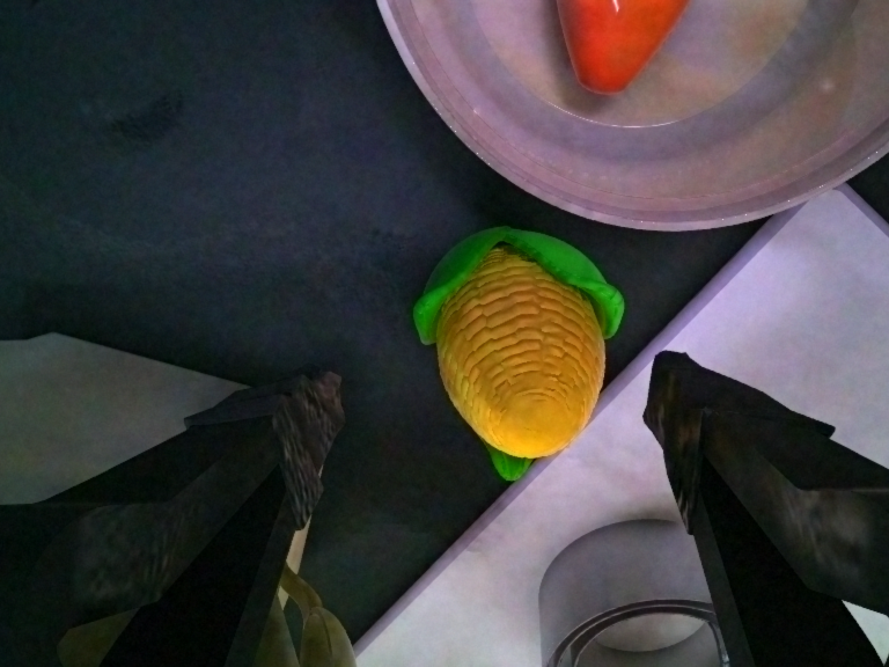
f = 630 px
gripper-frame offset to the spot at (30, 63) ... Left by 12.4 cm / up by 6.2 cm / forward by 6.5 cm.
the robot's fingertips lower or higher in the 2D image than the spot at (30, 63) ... Lower.
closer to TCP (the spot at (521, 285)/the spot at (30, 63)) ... The spot at (521, 285).
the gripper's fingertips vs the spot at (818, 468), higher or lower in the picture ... Higher.
